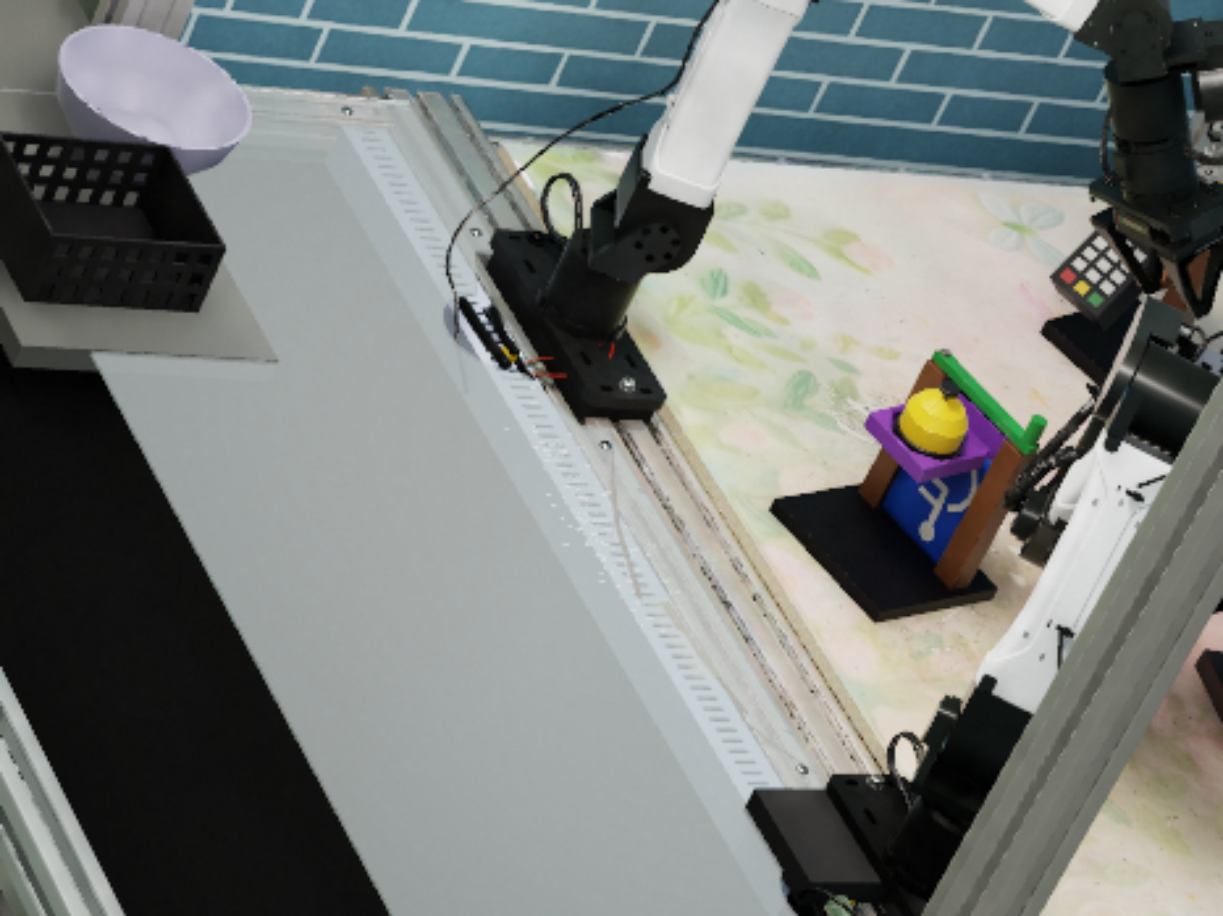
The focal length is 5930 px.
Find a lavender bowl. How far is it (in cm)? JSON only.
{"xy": [98, 103], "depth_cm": 443.3}
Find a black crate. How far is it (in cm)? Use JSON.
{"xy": [164, 271], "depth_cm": 424.1}
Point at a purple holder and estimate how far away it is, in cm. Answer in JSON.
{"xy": [980, 434], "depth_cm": 436.8}
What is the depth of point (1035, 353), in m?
4.748
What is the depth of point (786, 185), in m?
4.787
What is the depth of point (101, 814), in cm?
386.7
